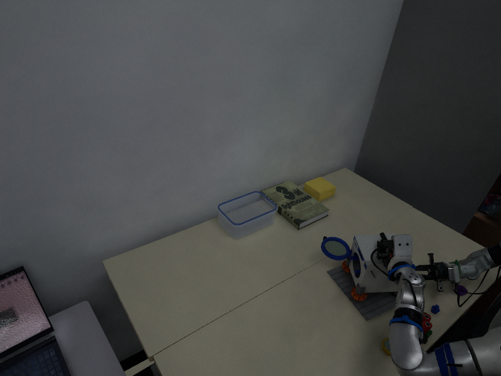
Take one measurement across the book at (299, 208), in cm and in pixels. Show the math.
Real span ≈ 24.8 cm
Edge pixels: (270, 187), (316, 221)
Apparent span = √((316 − 270)² + (221 − 187)²) = 57 px
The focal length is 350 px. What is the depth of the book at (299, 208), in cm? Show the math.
Distance from the camera = focal length × real span / apparent span = 350 × 24.8 / 57 = 152.3 cm
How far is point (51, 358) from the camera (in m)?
1.026
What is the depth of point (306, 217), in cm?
133.9
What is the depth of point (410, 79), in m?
1.521
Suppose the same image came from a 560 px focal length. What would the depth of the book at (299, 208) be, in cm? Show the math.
Distance from the camera = focal length × real span / apparent span = 560 × 24.8 / 57 = 243.6 cm
